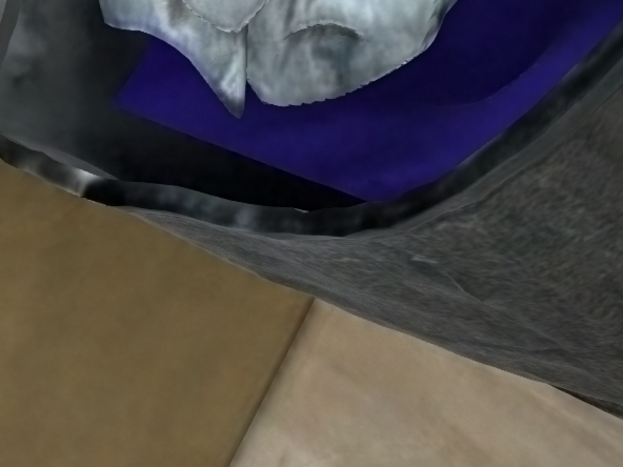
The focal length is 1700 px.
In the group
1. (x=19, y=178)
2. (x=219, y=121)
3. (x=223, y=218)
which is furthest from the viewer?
(x=19, y=178)

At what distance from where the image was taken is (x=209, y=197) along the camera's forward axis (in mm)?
536

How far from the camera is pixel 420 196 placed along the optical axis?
48.7cm

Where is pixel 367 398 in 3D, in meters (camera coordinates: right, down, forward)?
(0.029, 0.084, 0.866)

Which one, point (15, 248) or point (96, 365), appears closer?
point (15, 248)

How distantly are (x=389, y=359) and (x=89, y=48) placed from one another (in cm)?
27.3

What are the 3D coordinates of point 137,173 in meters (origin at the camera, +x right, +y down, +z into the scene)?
(-0.072, -0.025, 0.701)

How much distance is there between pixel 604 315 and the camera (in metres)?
0.563

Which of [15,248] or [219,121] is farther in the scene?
[15,248]

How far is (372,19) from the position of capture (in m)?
0.575

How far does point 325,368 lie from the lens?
2.910 ft

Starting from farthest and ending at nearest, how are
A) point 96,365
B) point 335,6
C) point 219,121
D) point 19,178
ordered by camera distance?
point 96,365 > point 19,178 > point 219,121 > point 335,6

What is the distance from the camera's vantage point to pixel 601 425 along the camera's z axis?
0.783 meters

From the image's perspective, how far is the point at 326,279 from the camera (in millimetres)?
595

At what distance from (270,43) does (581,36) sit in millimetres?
110

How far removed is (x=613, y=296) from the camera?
55.5 centimetres

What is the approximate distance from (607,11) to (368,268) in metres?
0.134

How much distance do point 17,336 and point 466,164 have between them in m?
0.337

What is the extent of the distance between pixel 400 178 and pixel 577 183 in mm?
97

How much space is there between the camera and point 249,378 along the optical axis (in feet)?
2.915

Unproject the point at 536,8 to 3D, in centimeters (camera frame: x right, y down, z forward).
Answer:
(8.8, -8.8, 66.5)

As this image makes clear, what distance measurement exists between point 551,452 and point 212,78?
296 millimetres

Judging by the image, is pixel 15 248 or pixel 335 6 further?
pixel 15 248
